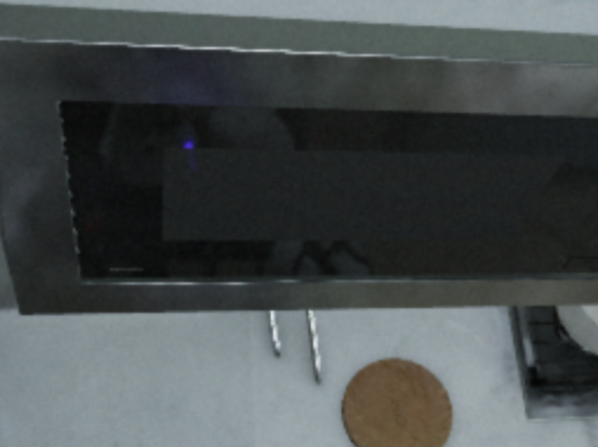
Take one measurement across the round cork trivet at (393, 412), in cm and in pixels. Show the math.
Actual size: about 18.2 cm
Opposite edges: (341, 412), (451, 412)
Size in pixels = 451 - 341 = 110 px
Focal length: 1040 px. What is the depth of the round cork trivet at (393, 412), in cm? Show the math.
Distance from the camera = focal length * actual size / size in pixels = 1040 * 18.2 / 110 = 172.1 cm
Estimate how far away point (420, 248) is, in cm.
109.7
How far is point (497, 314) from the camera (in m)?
1.839
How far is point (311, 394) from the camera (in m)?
1.690
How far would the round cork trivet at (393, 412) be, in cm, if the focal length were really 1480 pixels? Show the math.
Distance from the camera = focal length * actual size / size in pixels = 1480 * 18.2 / 110 = 244.9 cm
